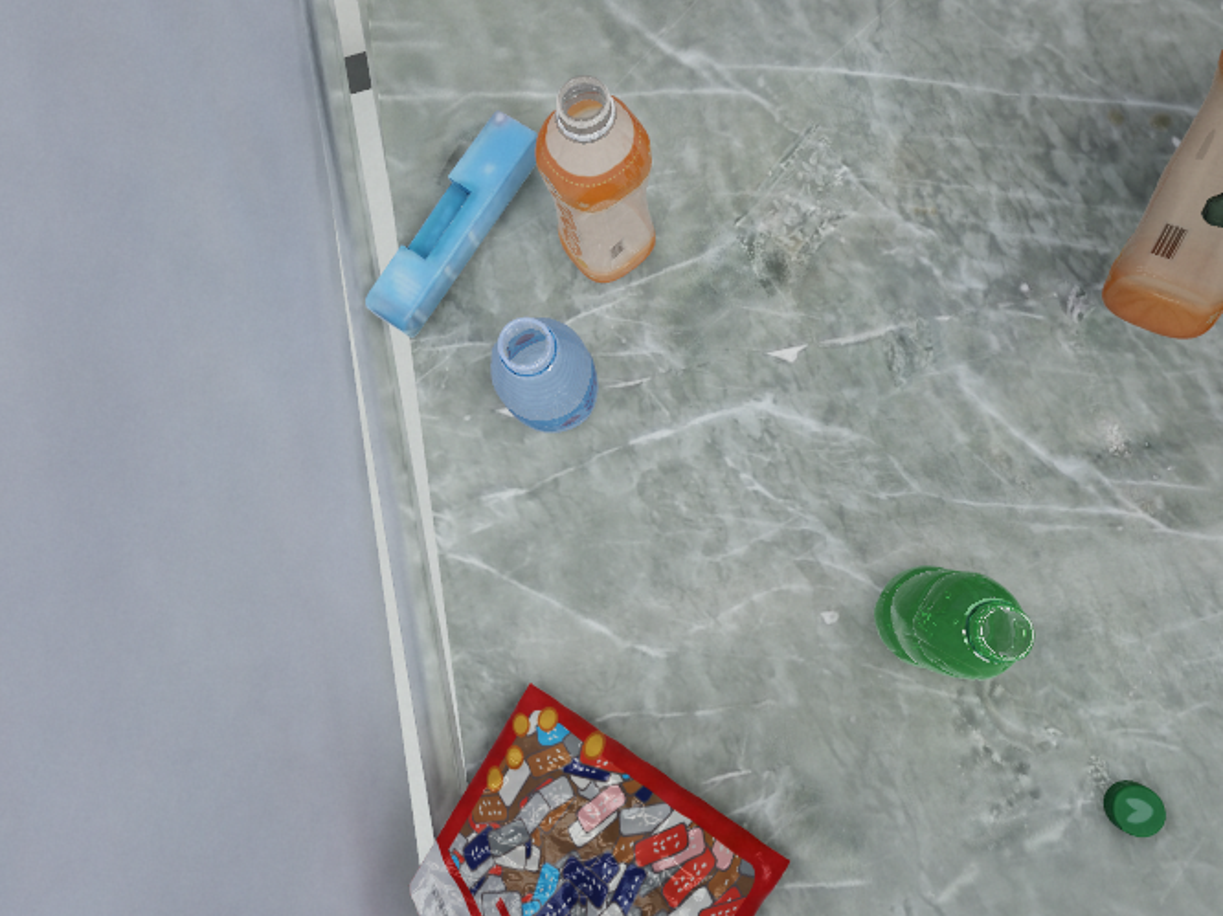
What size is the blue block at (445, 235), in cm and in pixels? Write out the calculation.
Actual span ≈ 17.1 cm
Endpoints: (386, 321), (523, 125)
Apparent span = √((523 − 386)² + (321 − 125)²) = 239 px
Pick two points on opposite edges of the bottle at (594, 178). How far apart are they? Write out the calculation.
Actual span ≈ 6.2 cm
Endpoints: (549, 192), (651, 161)
Apparent span = √((651 − 549)² + (192 − 161)²) = 107 px
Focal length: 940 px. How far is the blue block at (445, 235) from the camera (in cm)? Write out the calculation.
Distance from the camera = focal length × actual span ÷ apparent span = 940 × 17.1 ÷ 239 = 67.3 cm
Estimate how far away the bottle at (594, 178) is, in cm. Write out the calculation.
Distance from the camera = focal length × actual span ÷ apparent span = 940 × 6.2 ÷ 107 = 54.5 cm
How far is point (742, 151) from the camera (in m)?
0.680
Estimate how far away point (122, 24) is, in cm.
48.4
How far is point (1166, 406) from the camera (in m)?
0.606
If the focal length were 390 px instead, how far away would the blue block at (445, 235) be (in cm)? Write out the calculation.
Distance from the camera = focal length × actual span ÷ apparent span = 390 × 17.1 ÷ 239 = 27.9 cm
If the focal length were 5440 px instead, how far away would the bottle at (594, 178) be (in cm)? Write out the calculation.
Distance from the camera = focal length × actual span ÷ apparent span = 5440 × 6.2 ÷ 107 = 315.2 cm
